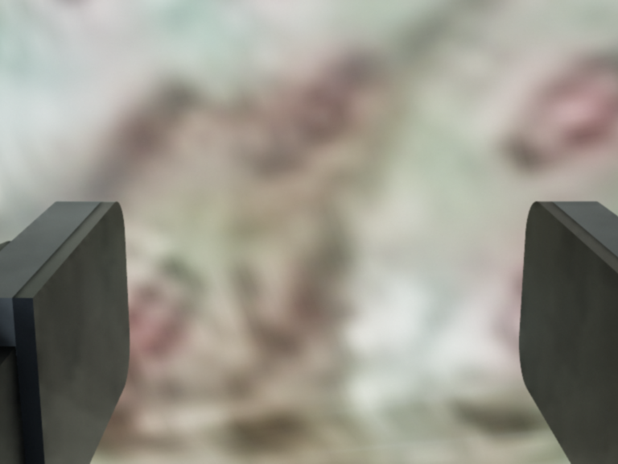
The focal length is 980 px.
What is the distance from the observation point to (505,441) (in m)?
0.163

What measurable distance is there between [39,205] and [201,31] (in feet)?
0.119

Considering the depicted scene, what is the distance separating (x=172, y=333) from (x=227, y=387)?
0.041ft

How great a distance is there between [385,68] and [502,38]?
17mm

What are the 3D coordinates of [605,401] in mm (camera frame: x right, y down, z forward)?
(26, 15, 86)

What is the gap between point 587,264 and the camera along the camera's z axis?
0.090 meters

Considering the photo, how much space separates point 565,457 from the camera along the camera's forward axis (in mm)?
164

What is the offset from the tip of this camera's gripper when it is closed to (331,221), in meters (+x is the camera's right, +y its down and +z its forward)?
(0.001, -0.009, 0.035)

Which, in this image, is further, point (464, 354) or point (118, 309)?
point (464, 354)

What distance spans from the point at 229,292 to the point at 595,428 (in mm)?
73

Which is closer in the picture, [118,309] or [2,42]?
[118,309]

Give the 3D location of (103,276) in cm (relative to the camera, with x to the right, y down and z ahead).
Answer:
(-2.1, 0.5, 10.1)

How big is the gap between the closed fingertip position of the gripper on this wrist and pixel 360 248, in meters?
0.038

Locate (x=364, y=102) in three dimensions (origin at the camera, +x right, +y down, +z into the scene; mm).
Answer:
(8, -19, 140)

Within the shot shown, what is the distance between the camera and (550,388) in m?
0.103

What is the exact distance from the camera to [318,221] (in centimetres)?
14.6

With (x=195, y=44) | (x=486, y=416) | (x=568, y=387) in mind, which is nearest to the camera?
(x=568, y=387)

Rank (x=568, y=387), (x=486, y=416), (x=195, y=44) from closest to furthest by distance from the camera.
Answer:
(x=568, y=387) < (x=195, y=44) < (x=486, y=416)

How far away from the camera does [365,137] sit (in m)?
0.142

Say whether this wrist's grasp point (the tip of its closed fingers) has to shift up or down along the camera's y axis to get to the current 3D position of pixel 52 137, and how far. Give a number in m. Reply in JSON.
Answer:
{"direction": "up", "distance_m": 0.021}

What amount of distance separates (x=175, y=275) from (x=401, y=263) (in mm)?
34

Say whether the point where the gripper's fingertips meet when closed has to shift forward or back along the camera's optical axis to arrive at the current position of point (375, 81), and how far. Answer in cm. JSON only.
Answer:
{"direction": "forward", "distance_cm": 2.9}

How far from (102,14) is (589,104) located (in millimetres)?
71

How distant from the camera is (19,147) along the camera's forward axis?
0.476 ft

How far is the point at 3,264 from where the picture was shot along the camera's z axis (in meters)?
0.084

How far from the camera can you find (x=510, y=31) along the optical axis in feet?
0.451

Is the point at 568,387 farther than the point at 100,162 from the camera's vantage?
No
